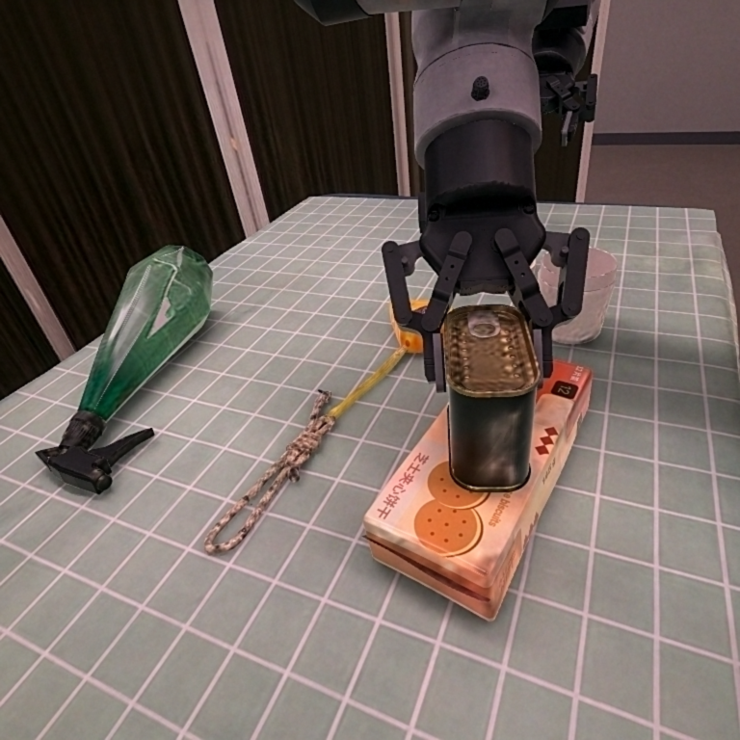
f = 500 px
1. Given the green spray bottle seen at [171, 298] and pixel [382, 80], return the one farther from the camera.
pixel [382, 80]
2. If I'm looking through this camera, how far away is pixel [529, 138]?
roughly 33.3 centimeters
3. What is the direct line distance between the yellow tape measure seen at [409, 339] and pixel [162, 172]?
roughly 81.3 centimeters
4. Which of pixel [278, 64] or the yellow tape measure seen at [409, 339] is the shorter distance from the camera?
the yellow tape measure seen at [409, 339]
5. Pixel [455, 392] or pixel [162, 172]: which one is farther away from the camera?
pixel [162, 172]
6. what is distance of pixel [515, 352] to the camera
roughly 31.4 centimeters
